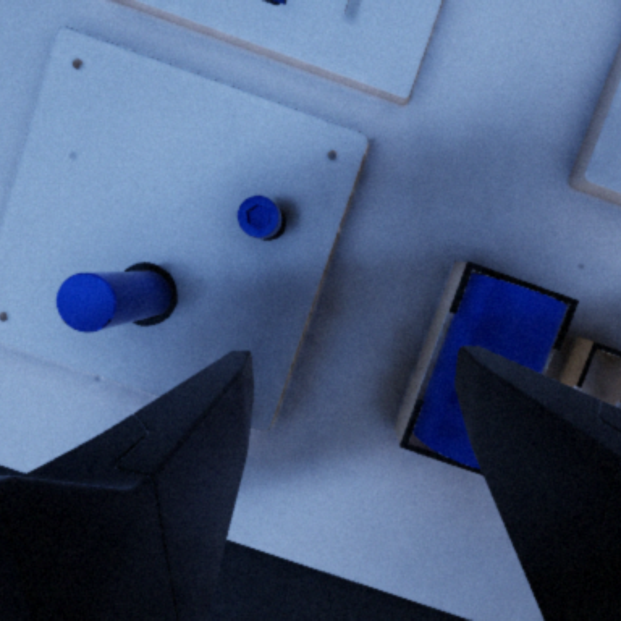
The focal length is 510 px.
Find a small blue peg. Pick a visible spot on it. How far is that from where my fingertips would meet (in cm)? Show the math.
Where the fingertips would meet: at (355, 371), depth ≈ 11.0 cm
Small blue peg: at (262, 212), depth ≈ 16.0 cm
Ahead = object depth - fingertip depth = 16.0 - 11.0 = 5.0 cm
Right of the fingertips ≈ -2.8 cm
Down from the fingertips ≈ -4.4 cm
Straight-line distance = √(ahead² + right² + down²) = √(5.0² + (-2.8)² + (-4.4)²) = 7.2 cm
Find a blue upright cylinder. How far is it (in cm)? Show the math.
Position in the image: (112, 293)
Edge pixels: (114, 271), (114, 326)
Size in the image = 326 - 271 = 55 px
Physical size ≈ 1.6 cm
Depth = focal length × physical size / size in the image = 510 × 1.6 / 55 = 14.8 cm
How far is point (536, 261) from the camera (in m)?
0.184
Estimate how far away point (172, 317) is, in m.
0.177
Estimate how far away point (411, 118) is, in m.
0.180
